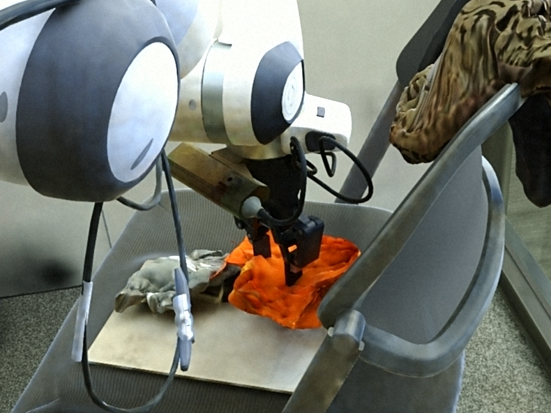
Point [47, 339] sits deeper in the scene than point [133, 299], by 115.9cm.
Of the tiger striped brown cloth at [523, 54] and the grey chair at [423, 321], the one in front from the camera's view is the tiger striped brown cloth.
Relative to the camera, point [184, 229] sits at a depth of 128.1cm.
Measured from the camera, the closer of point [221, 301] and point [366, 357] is point [366, 357].
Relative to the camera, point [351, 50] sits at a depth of 216.8cm.
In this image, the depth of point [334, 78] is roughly 220.1cm.
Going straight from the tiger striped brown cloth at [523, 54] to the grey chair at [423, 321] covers 28.1cm.
